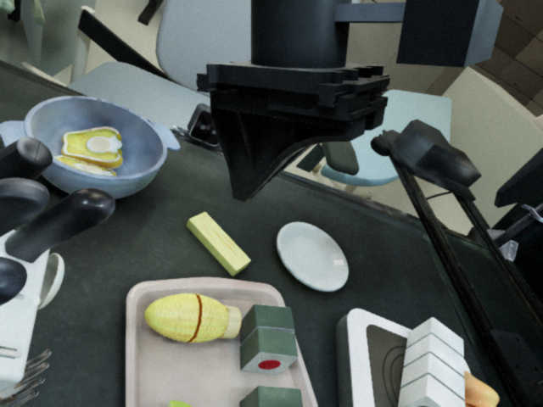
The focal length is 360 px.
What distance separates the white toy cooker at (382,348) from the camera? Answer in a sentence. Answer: Looking through the camera, the white toy cooker at (382,348) is about 34.8 centimetres away.
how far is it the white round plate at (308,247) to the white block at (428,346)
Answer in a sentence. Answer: Measured point to point, the white round plate at (308,247) and the white block at (428,346) are 17.4 centimetres apart.
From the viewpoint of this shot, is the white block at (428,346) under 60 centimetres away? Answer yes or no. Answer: Yes
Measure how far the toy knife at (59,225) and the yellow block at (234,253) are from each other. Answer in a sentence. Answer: Taking depth into account, the toy knife at (59,225) and the yellow block at (234,253) are 22.3 centimetres apart.
